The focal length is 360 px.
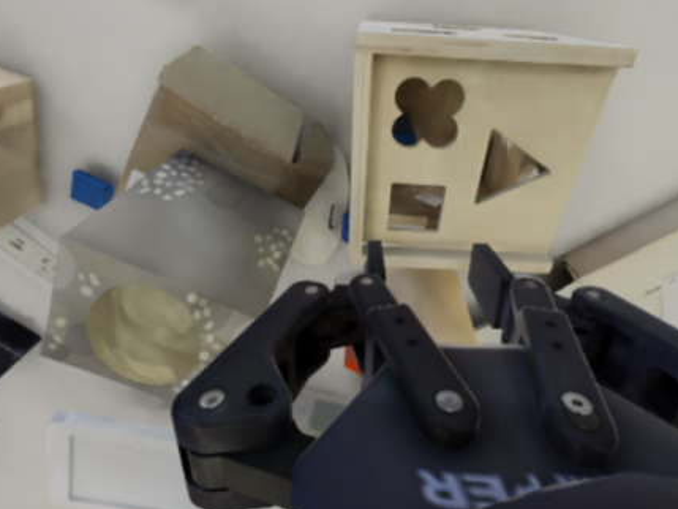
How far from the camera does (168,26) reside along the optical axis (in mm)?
291

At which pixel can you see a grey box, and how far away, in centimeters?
(138,318), 22.5 centimeters

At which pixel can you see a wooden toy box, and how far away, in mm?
(476, 162), 206 mm

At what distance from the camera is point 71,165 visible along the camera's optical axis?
1.224 feet

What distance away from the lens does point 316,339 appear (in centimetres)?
12.1

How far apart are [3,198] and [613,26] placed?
54.6 centimetres

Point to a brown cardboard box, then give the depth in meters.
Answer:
(177,116), 0.282 meters

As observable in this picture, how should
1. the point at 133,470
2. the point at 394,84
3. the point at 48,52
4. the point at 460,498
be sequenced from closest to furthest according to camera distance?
1. the point at 460,498
2. the point at 394,84
3. the point at 48,52
4. the point at 133,470

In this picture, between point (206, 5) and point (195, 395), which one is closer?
point (195, 395)

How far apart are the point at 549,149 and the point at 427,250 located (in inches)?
3.82

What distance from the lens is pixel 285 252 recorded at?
271 mm

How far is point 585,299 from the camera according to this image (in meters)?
0.111

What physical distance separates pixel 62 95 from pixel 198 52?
0.500ft

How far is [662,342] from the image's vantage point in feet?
0.301

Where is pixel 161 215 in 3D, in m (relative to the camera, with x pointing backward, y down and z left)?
(-0.237, -0.026, 0.110)

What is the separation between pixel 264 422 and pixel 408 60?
0.176 metres

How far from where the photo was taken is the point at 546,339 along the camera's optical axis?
0.087 m

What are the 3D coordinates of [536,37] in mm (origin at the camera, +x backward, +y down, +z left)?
(-200, -134, -121)

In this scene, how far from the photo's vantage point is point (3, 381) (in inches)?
23.41

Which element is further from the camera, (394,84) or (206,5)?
(206,5)
